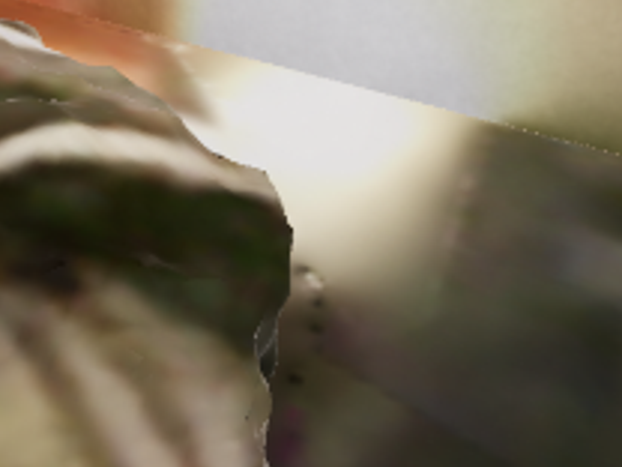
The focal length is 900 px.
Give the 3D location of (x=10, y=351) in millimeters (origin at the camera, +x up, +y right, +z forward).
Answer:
(-14, -35, 100)

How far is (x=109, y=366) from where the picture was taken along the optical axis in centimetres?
9.8

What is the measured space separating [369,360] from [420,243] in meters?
0.03

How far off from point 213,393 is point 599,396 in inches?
2.81

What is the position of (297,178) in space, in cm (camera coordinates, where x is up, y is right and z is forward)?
(1.1, -0.3, 18.0)

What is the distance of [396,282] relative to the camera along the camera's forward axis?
16.0 cm

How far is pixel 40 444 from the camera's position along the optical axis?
0.10 meters

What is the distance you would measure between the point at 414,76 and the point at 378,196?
10.4cm

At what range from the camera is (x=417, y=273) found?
0.16m

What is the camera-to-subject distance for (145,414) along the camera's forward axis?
0.321 ft

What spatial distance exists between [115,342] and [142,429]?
0.01 metres

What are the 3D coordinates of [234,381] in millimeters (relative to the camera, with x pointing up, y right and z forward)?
(-18, -9, 107)

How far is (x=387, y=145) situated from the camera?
7.61 inches

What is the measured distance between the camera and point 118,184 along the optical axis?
11.0cm

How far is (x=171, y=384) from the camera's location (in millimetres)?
100

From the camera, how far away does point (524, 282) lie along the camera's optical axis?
0.17 meters
